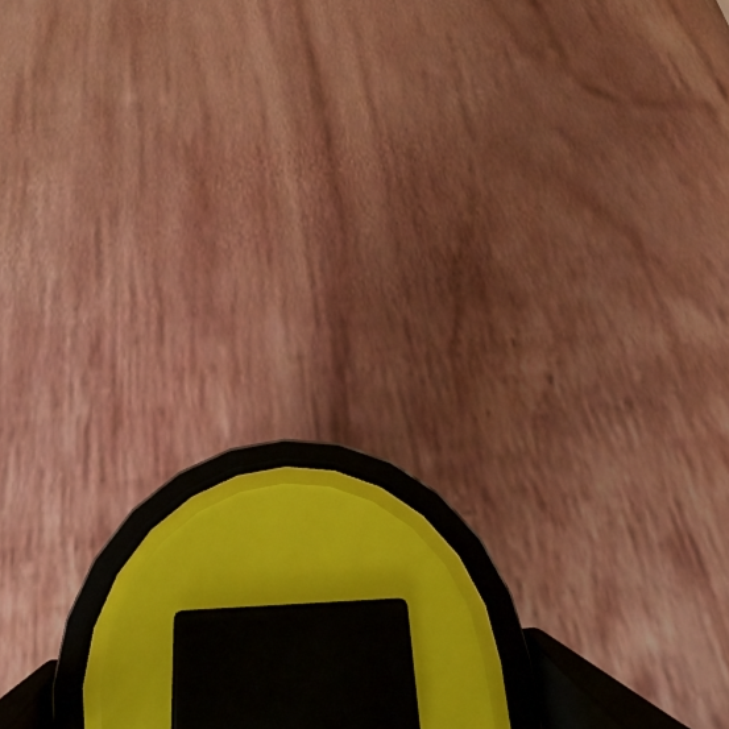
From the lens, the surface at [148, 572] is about 0.09 m away.
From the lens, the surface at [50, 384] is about 0.16 m away.
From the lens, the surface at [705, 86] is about 0.21 m away.
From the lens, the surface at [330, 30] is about 0.21 m away.
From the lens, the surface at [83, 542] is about 0.15 m away.
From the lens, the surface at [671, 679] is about 0.15 m away.
